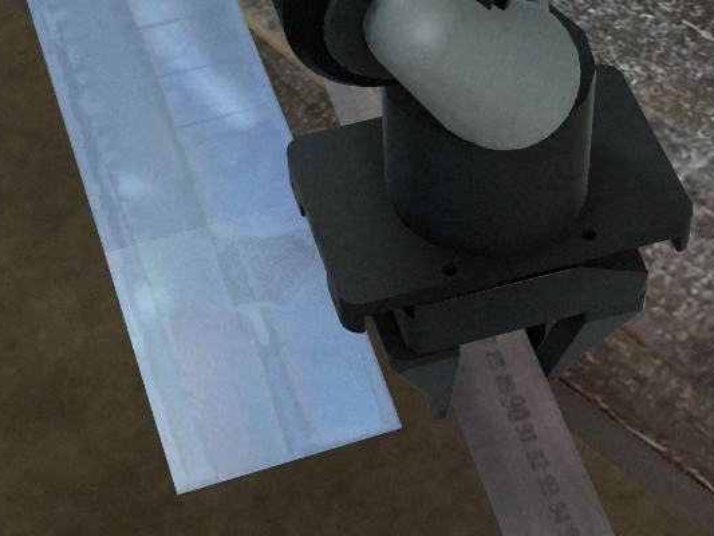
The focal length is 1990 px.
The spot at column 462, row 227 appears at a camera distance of 534mm.
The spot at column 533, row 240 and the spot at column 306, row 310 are 143mm apart.
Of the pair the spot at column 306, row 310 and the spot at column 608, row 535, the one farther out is the spot at column 306, row 310.
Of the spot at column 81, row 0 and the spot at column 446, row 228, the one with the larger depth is the spot at column 81, row 0.
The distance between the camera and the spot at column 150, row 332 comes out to 663mm.
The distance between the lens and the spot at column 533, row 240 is 541mm.
